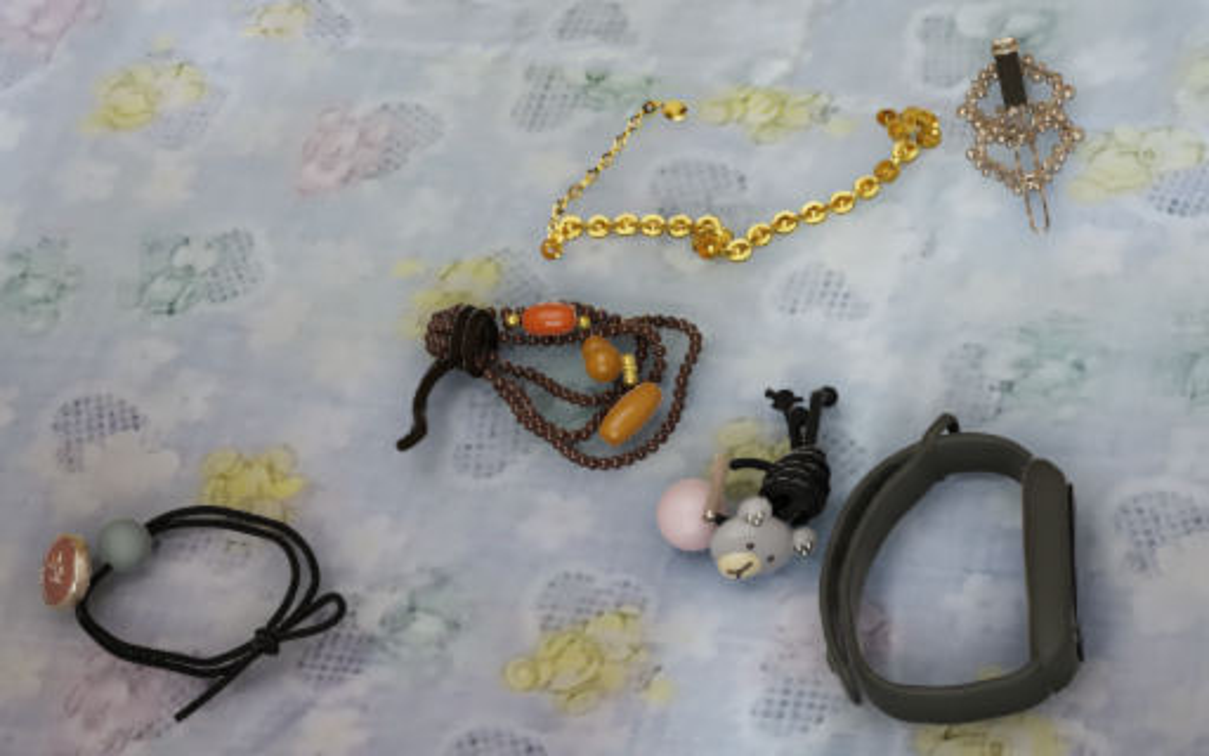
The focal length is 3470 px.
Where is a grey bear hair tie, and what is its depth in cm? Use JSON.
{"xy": [785, 494], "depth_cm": 75.4}
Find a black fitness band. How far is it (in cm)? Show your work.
Location: (860, 551)
Edge pixels: (821, 569), (1080, 569)
Size in pixels = 1080 - 821 = 259 px
Real size ~ 5.5 cm
Distance from the camera = focal length * real size / size in pixels = 3470 * 5.5 / 259 = 73.7 cm
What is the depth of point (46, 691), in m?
0.781
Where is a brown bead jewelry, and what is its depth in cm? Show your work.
Location: (459, 341)
Edge pixels: (427, 369), (686, 395)
Size in pixels = sqrt((686 - 427)**2 + (395 - 369)**2) = 260 px
Real size ~ 6.0 cm
Distance from the camera = focal length * real size / size in pixels = 3470 * 6.0 / 260 = 80.1 cm
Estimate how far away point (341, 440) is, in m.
0.805
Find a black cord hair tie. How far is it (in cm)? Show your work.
Location: (131, 542)
Edge pixels: (97, 642), (286, 524)
Size in pixels = sqrt((286 - 97)**2 + (642 - 524)**2) = 223 px
Real size ~ 5.0 cm
Distance from the camera = focal length * real size / size in pixels = 3470 * 5.0 / 223 = 77.8 cm
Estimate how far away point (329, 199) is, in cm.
85.0
